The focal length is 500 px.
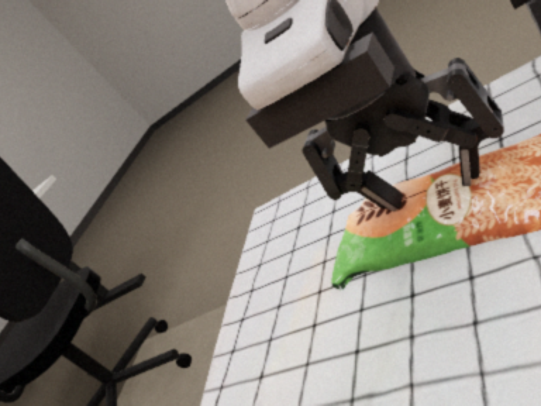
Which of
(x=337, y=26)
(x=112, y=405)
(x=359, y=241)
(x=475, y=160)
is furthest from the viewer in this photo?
(x=112, y=405)

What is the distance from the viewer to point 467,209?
1.218 ft

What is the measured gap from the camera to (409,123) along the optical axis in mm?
353

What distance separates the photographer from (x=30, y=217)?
5.630 ft

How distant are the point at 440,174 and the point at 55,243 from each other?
1.638 metres

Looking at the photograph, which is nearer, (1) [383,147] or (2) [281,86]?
(2) [281,86]

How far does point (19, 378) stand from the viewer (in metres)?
1.598

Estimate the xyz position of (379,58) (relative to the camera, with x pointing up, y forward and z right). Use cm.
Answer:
(8.1, 27.6, 6.1)

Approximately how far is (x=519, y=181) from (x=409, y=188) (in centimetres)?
9.4

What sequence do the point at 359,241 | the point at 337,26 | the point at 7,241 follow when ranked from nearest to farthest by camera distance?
1. the point at 337,26
2. the point at 359,241
3. the point at 7,241

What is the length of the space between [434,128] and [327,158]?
0.315 feet

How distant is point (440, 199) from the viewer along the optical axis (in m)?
0.392

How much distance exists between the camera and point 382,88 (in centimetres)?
27.5

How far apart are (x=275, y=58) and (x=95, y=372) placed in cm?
189.9

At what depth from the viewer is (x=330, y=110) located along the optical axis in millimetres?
294

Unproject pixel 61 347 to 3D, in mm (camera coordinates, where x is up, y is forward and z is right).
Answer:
(-462, 1605, -668)

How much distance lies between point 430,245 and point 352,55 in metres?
0.179

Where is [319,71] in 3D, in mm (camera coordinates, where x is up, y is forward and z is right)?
(72, 270, 27)

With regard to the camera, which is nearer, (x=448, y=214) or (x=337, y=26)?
(x=337, y=26)

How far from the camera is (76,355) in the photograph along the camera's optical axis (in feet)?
6.115

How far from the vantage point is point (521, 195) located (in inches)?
13.93

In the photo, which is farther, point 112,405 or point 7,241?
point 112,405

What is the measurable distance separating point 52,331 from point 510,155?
5.290ft
